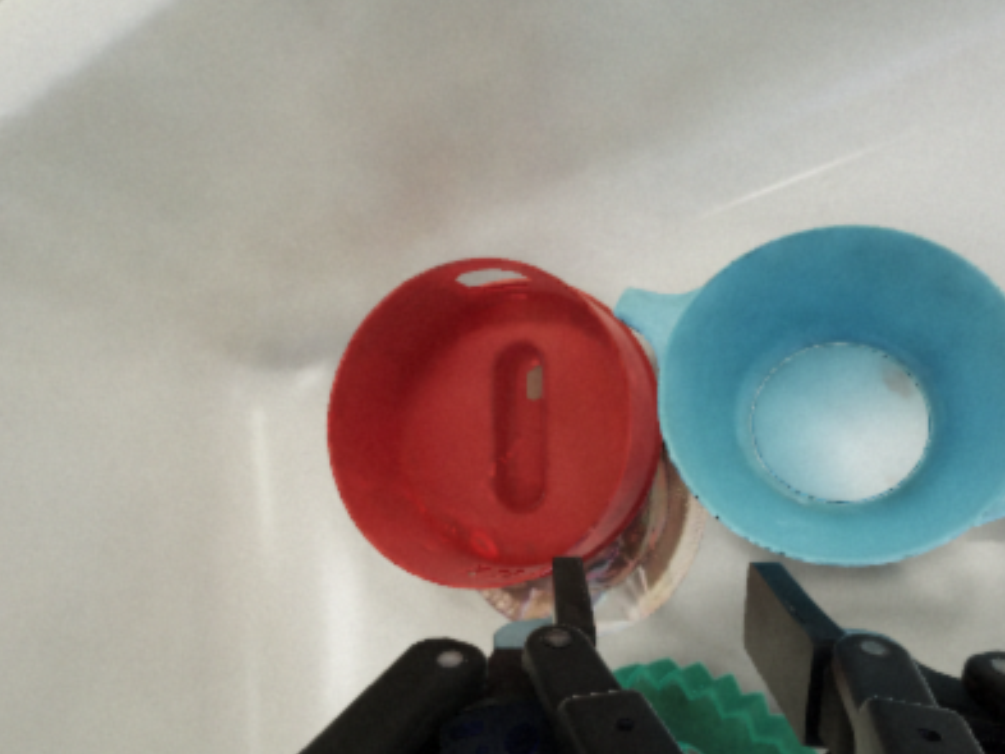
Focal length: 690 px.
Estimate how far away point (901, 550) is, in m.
0.178
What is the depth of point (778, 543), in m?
0.195
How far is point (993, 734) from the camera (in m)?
0.105
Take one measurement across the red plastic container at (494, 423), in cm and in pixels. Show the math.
Real span ≈ 12.1 cm
Edges: (494, 258), (494, 587)
Span in the image = 587 - 258 = 329 px
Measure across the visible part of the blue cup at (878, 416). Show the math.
Real span ≈ 9.5 cm
Edges: (853, 225), (897, 561)
Span in the image = sqrt((897 - 853)^2 + (561 - 225)^2) = 339 px
